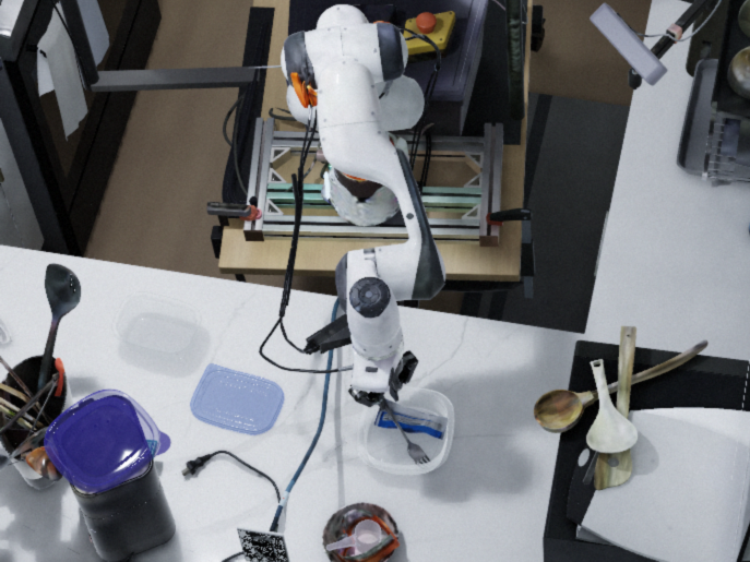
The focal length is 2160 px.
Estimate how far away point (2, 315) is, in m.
4.04
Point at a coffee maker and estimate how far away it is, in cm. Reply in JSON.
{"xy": [117, 536], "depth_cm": 368.4}
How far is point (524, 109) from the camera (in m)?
4.50
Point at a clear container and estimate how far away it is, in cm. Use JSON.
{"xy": [153, 322], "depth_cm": 403.1}
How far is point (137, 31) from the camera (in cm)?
537.4
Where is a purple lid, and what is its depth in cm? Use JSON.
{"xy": [103, 437], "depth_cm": 360.6}
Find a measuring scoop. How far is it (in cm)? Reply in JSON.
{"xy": [371, 534], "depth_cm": 378.2}
